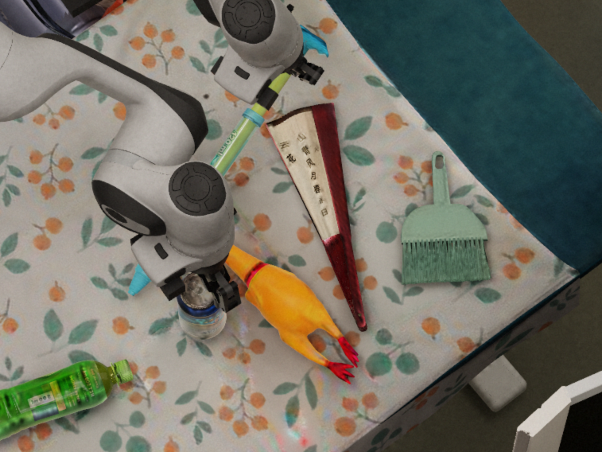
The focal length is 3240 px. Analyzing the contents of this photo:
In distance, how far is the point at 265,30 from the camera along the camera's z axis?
13.475 ft

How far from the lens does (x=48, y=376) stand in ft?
14.251

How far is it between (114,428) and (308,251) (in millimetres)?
364

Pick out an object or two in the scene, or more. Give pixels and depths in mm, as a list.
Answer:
- yellow rubber chicken [294,327]: 4372 mm
- light green small brush [436,221]: 4467 mm
- green plastic bottle [13,404]: 4323 mm
- blue green toy water gun [250,122]: 4424 mm

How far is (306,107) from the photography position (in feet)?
14.843

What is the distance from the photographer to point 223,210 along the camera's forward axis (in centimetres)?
396.9

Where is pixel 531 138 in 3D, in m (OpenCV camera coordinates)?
(0.322, -0.122, 4.521)

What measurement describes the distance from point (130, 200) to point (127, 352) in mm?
471

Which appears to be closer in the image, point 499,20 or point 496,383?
point 499,20

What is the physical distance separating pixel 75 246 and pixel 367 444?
19.14 inches

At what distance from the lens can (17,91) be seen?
3887 mm

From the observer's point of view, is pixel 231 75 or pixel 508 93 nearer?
pixel 231 75

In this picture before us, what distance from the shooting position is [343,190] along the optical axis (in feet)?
14.680

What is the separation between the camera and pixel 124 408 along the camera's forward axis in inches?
172.75

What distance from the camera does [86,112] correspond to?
4535mm

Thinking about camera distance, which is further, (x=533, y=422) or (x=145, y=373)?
(x=145, y=373)

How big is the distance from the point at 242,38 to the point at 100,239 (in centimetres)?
48.8

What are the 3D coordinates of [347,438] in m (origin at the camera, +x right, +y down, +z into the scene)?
(0.063, 0.286, 4.373)
